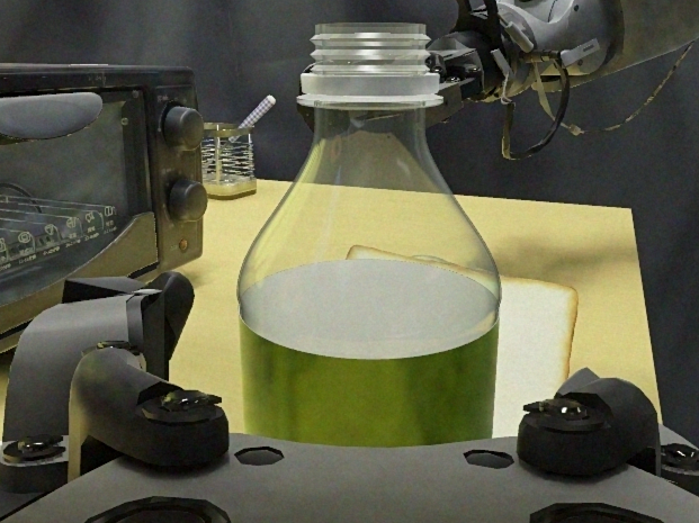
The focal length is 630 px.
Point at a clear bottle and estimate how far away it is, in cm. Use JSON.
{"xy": [338, 316], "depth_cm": 12.4}
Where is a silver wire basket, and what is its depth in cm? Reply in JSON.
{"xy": [229, 191], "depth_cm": 91.2}
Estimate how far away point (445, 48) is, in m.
0.499
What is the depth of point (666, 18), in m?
0.548
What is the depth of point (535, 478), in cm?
6.6
